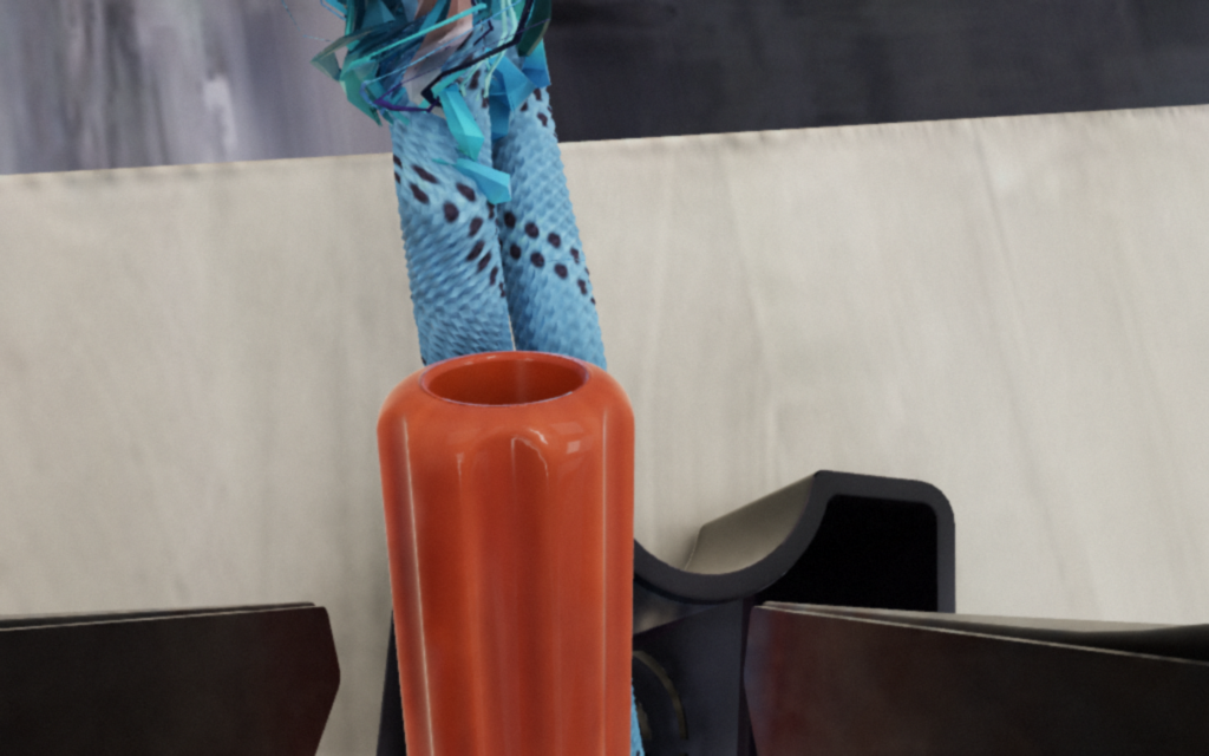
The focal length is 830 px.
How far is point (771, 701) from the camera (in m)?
0.080
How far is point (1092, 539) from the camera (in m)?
0.231
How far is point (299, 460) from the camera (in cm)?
17.2
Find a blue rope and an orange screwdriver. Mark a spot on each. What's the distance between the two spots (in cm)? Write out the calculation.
Blue rope: pixel (457, 183), depth ≈ 10.0 cm
Orange screwdriver: pixel (484, 497), depth ≈ 8.4 cm
Gap in the image plane ≈ 3.6 cm
Depth gap = 10.0 - 8.4 = 1.6 cm
Straight-line distance = sqrt(gap in the image plane^2 + depth gap^2) = sqrt(3.6^2 + 1.6^2) = 3.9 cm
